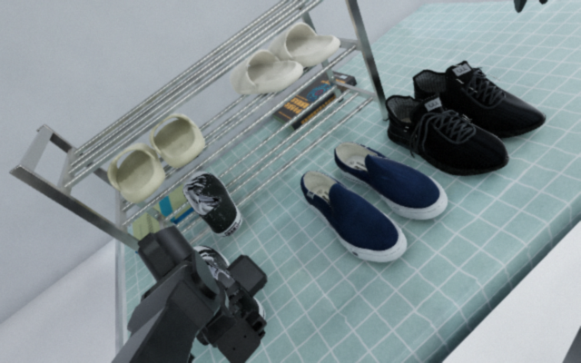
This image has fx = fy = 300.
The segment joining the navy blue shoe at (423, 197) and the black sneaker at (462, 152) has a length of 11.9 cm.
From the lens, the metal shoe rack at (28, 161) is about 47.9 cm away.
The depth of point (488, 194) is 52.1 cm.
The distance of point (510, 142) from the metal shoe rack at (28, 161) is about 85.1 cm.
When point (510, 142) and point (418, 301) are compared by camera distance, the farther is point (510, 142).
